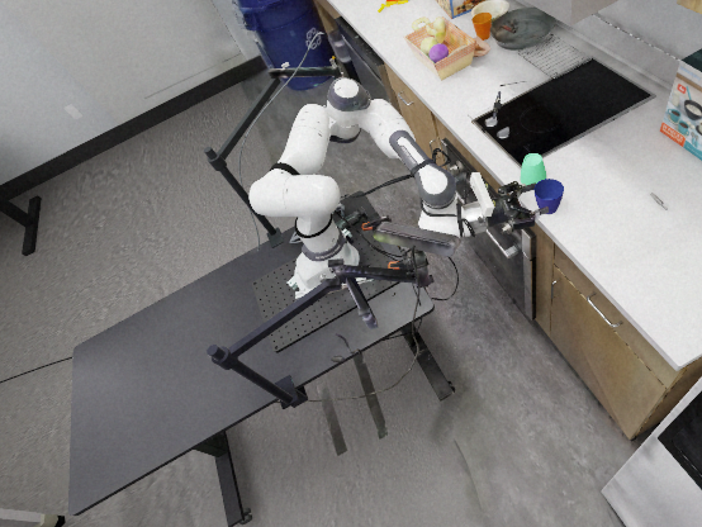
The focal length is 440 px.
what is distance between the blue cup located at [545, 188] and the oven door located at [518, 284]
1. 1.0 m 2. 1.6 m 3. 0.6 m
3. 0.6 m

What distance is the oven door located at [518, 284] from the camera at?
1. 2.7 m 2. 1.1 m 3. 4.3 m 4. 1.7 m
4. 1.7 m

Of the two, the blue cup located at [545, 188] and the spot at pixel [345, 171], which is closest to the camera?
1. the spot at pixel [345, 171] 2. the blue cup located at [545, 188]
2. the blue cup located at [545, 188]

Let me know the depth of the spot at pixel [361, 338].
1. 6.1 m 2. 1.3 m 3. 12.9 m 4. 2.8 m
2. 1.3 m

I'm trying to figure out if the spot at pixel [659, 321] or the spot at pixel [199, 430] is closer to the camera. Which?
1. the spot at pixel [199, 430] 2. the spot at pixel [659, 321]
2. the spot at pixel [659, 321]

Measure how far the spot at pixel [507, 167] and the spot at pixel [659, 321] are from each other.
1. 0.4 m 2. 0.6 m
2. 0.6 m

